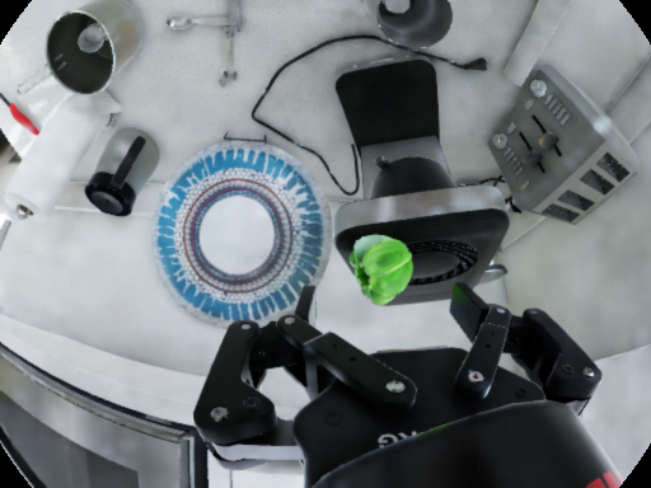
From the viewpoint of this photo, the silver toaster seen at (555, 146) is 12.0 inches away.
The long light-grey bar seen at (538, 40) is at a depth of 9.1 inches.
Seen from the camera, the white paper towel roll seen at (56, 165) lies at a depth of 11.3 inches.
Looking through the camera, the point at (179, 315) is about 21.3 inches away.
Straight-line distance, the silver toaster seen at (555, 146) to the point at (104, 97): 34.5 inches.
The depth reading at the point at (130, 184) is 17.9 inches.
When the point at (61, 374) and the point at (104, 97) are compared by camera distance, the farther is the point at (104, 97).
